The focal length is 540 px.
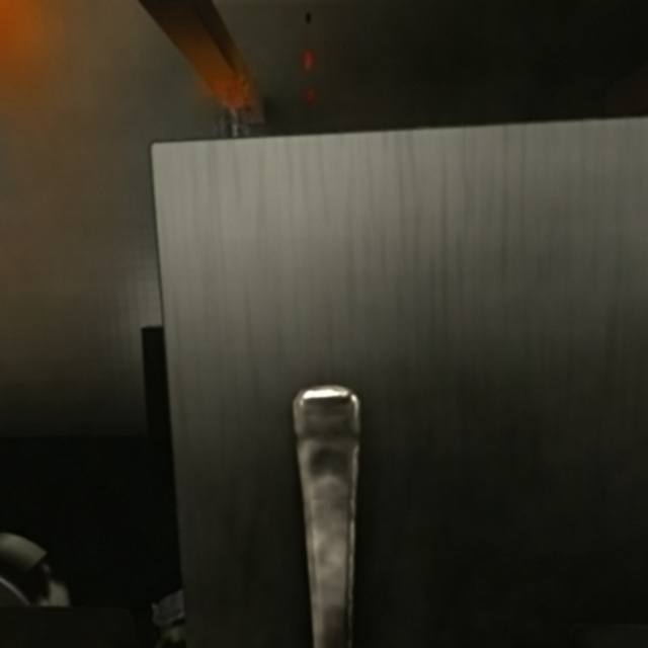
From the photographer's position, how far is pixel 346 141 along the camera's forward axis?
131mm

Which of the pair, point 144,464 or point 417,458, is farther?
point 144,464

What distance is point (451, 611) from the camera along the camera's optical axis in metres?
0.145

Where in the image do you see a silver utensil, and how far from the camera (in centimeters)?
(331,575), 13.9 centimeters

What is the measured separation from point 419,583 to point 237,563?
49 mm

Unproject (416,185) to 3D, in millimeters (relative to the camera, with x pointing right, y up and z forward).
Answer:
(23, 34, 132)

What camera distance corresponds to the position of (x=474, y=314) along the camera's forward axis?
5.32 inches

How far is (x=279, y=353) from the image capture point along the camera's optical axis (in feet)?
0.455

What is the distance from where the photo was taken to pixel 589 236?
0.132m

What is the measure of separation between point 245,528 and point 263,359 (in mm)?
46

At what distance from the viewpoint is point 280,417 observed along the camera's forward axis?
0.141 metres

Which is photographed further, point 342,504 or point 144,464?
point 144,464

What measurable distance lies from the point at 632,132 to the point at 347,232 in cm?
7.1

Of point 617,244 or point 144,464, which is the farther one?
point 144,464

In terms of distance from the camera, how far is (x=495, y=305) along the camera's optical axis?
0.135 meters

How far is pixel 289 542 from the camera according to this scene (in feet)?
0.476

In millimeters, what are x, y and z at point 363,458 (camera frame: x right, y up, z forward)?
(10, -35, 141)

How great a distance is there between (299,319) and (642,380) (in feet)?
0.286
